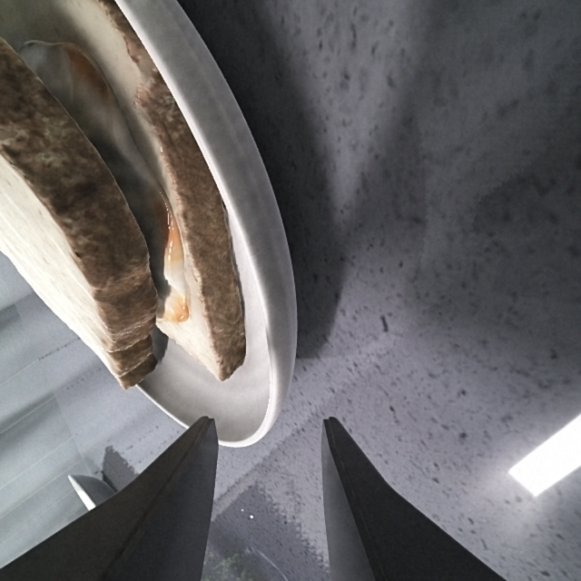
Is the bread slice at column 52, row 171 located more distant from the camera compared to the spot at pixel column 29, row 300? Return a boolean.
false
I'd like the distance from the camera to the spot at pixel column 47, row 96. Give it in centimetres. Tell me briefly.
About 13.1 cm from the camera.
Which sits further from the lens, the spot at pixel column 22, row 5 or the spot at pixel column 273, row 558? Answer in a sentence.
The spot at pixel column 273, row 558 is farther.
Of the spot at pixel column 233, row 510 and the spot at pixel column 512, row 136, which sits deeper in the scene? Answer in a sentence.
It would be the spot at pixel column 233, row 510.
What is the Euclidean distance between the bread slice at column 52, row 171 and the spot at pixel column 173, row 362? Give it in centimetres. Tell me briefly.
13.1 cm
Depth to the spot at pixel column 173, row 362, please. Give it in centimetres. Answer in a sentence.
I'd say 24.5 cm.
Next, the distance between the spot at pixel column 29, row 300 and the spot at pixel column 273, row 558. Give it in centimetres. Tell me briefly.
Roughly 33.5 cm in a straight line.
